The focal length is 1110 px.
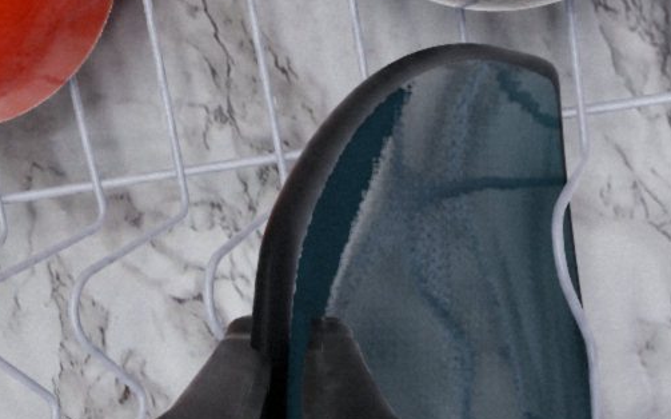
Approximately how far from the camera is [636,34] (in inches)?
13.24

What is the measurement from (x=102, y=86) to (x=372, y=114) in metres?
0.20

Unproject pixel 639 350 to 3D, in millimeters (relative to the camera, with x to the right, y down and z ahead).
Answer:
(99, 46, 359)

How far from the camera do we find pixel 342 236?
18.2cm

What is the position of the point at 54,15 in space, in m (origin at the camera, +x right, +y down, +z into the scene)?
(-0.076, -0.052, 0.299)

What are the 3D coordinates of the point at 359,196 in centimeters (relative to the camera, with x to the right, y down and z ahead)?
(0.4, -0.2, 18.9)

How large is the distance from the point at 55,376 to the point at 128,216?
0.215ft

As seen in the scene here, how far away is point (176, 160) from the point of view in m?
0.33

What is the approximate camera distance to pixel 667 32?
335 mm

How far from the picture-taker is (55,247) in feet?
1.04

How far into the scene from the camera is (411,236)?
0.729 feet

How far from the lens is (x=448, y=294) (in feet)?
0.79

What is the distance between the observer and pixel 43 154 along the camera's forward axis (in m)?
0.37

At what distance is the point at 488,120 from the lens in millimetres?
253
